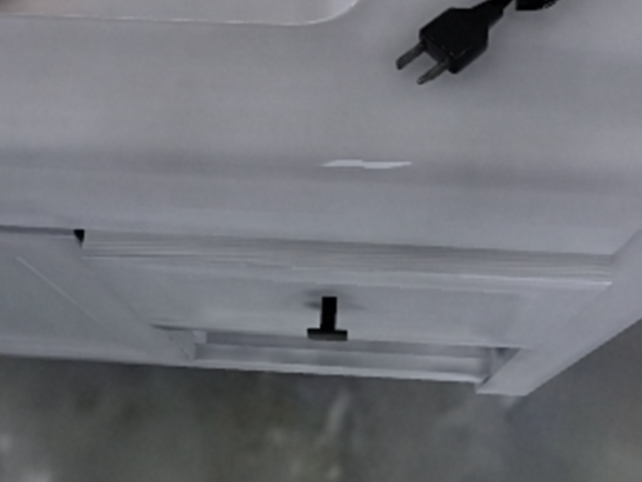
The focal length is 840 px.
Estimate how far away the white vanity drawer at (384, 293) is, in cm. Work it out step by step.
Actual span ≈ 29.3 cm
Edges: (105, 280), (587, 303)
Apparent span = √((587 − 105)² + (303 − 280)²) = 483 px
Distance from the camera = focal length × actual span ÷ apparent span = 840 × 29.3 ÷ 483 = 51.0 cm
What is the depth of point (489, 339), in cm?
62.0
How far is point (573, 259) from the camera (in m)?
0.468
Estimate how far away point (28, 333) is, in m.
0.791
